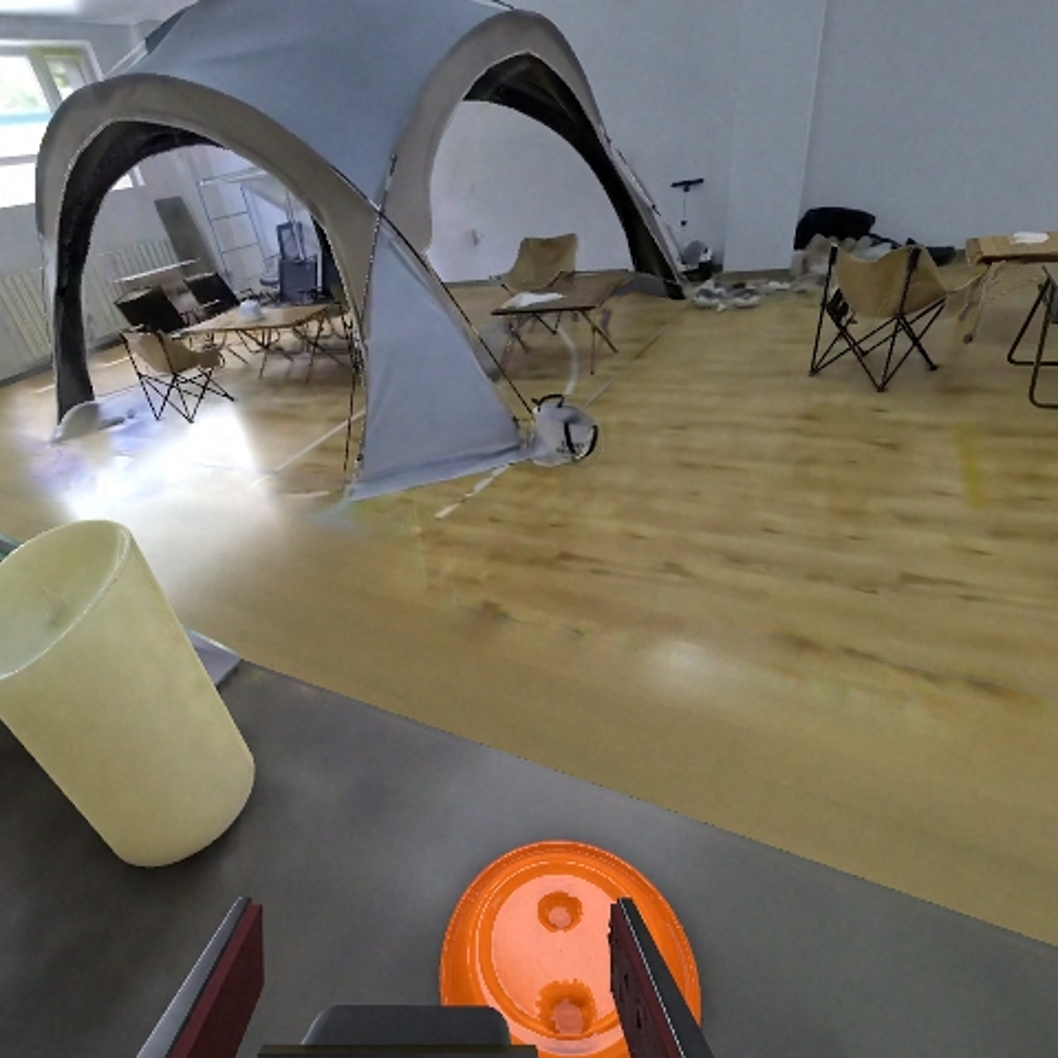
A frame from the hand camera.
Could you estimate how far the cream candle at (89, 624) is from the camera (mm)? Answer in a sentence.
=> The cream candle at (89, 624) sits about 214 millimetres away.
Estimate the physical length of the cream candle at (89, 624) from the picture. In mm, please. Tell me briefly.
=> Around 156 millimetres long.
